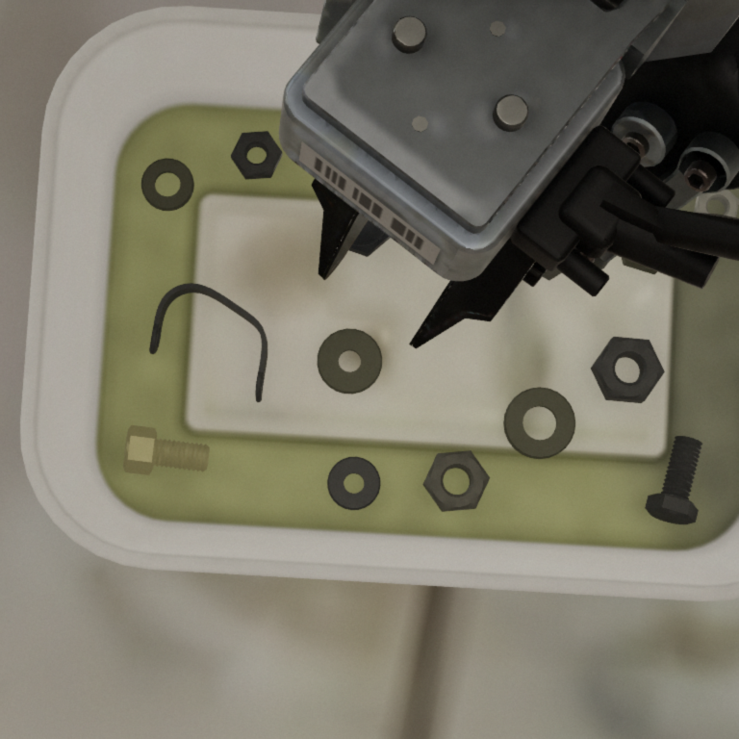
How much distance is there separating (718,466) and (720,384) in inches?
0.80

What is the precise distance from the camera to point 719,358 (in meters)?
0.54

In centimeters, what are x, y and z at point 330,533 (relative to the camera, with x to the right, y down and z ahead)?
(-0.9, 4.0, 52.7)

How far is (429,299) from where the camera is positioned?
0.54 metres

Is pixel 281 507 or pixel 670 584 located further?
pixel 281 507

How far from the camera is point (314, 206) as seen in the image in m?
0.54

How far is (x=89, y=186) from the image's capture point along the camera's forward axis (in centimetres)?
51.8

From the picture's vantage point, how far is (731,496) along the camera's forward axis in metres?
0.53

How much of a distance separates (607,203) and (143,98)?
0.694ft

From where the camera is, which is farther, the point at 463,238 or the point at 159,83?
the point at 159,83

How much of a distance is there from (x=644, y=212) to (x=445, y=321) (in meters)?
0.13

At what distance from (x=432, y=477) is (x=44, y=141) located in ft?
0.40

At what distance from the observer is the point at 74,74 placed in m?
0.49

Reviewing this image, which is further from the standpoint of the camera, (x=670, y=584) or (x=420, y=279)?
(x=420, y=279)

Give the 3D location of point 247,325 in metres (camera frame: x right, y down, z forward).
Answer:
(-0.030, -0.011, 0.534)

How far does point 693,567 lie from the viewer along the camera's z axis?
50.9cm

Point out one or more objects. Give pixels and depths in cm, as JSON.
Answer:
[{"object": "short dark bolt", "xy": [684, 459], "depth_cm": 52.8}, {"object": "hex nut", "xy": [435, 472], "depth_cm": 52.7}, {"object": "washer", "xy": [355, 342], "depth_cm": 53.1}, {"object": "bent dark band", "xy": [257, 325], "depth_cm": 52.5}]

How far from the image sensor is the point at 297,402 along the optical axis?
0.53 meters
